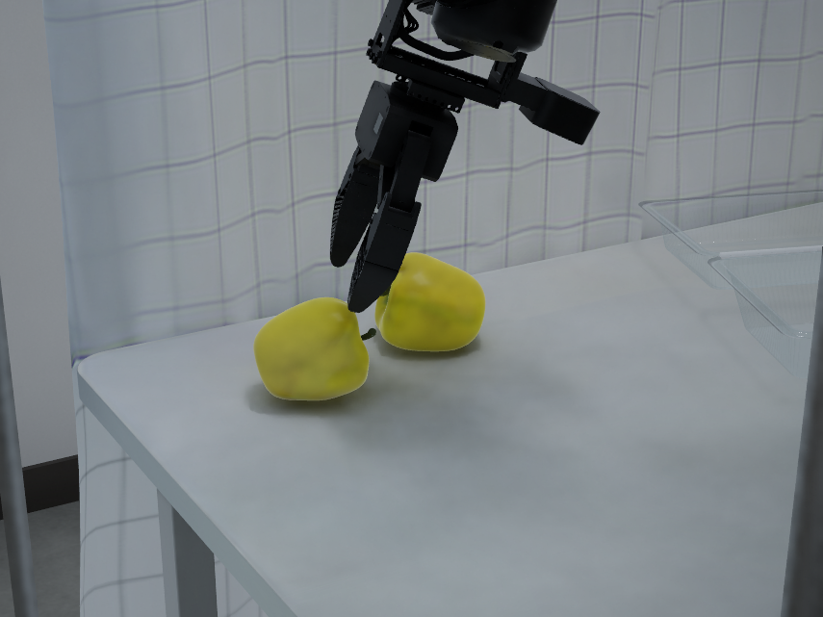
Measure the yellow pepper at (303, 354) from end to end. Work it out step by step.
Physical size ≈ 9.9 cm
Edge pixels: (257, 370), (376, 331)
Size in the image = √((376 - 257)² + (370 - 331)²) = 125 px
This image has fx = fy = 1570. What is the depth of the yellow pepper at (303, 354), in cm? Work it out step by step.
Distance from the camera = focal length · physical size / size in the image = 1570 · 9.9 / 125 = 124.3 cm
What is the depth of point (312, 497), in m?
1.087
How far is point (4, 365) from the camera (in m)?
1.363
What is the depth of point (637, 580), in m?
0.980
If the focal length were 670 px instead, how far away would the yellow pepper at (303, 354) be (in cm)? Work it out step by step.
Distance from the camera = focal length · physical size / size in the image = 670 · 9.9 / 125 = 53.1 cm
